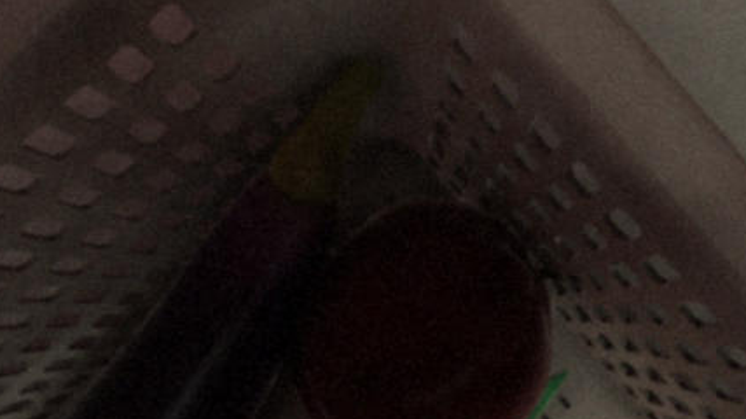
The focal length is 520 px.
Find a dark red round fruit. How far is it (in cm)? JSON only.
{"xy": [404, 381], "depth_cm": 11.6}
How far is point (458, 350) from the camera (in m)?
0.116
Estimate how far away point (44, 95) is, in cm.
8.7
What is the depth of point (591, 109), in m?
0.075
